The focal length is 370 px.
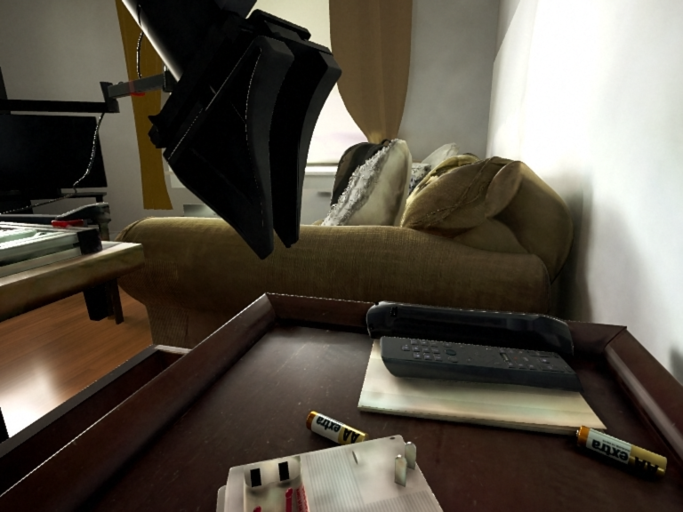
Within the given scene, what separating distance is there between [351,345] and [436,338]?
3.73 inches

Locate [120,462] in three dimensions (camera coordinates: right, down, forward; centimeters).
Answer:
(-15.1, 14.2, 25.6)

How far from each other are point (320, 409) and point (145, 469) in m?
0.134

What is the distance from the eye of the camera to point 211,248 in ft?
2.580

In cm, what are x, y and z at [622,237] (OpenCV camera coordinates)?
(38.1, -2.5, 50.9)

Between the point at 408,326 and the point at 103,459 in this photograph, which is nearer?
the point at 103,459

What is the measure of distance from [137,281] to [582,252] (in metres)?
0.897

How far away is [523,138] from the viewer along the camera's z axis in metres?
1.298

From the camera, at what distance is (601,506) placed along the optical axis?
0.231 meters

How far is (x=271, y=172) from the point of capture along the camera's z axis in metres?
0.258

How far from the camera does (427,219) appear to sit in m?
0.734

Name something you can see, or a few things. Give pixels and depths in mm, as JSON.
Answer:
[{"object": "battery", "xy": [314, 423], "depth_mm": 288}, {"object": "black remote", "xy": [425, 354], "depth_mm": 346}, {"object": "throw pillow", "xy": [363, 204], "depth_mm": 923}, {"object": "sofa back cushion", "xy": [463, 192], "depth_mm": 704}]

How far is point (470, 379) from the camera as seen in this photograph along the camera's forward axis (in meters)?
0.337

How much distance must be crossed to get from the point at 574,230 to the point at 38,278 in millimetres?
860

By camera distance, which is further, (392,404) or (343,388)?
(343,388)

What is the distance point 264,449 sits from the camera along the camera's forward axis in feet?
0.913

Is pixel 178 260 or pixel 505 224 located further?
pixel 178 260

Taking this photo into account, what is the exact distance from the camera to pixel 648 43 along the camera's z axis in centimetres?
46.9
